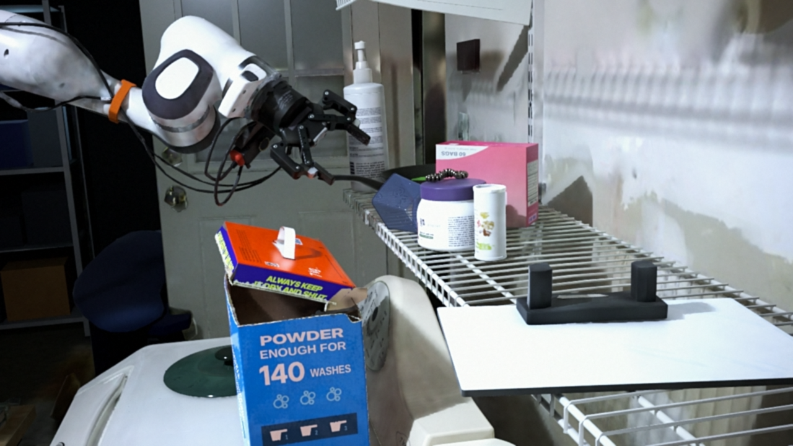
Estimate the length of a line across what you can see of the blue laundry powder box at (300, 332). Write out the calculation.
True size ≈ 17.5 cm
Edges: (230, 334), (362, 332)
Apparent size = √((362 − 230)² + (334 − 332)²) = 132 px
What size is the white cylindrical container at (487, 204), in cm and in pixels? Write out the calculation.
True size ≈ 8.6 cm
Edges: (489, 193), (490, 260)
Apparent size = √((490 − 489)² + (260 − 193)²) = 67 px
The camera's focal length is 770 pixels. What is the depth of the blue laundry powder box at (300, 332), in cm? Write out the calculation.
Depth = focal length × true size ÷ apparent size = 770 × 17.5 ÷ 132 = 102.1 cm
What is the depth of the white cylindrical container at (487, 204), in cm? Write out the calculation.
Depth = focal length × true size ÷ apparent size = 770 × 8.6 ÷ 67 = 98.8 cm
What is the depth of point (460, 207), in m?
1.003
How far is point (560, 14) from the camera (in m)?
1.272
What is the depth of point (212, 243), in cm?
274.1
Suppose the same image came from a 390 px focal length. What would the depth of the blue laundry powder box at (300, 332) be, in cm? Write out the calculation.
Depth = focal length × true size ÷ apparent size = 390 × 17.5 ÷ 132 = 51.7 cm
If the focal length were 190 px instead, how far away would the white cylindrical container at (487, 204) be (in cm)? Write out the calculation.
Depth = focal length × true size ÷ apparent size = 190 × 8.6 ÷ 67 = 24.4 cm
